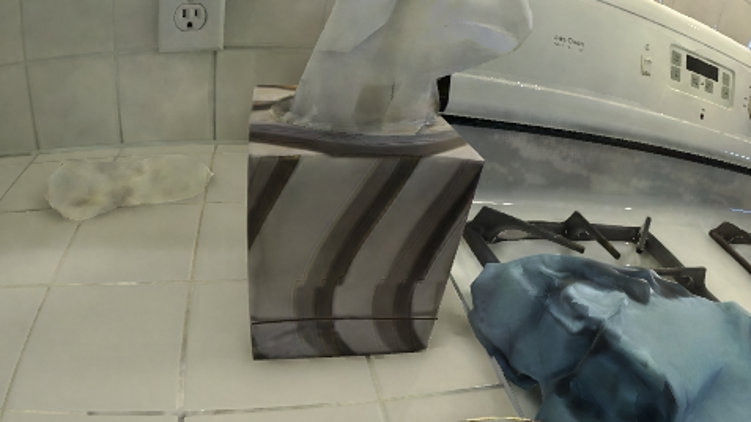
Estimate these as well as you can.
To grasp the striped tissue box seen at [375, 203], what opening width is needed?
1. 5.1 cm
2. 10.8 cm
2
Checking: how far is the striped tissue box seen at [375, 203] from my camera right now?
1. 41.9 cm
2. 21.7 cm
2
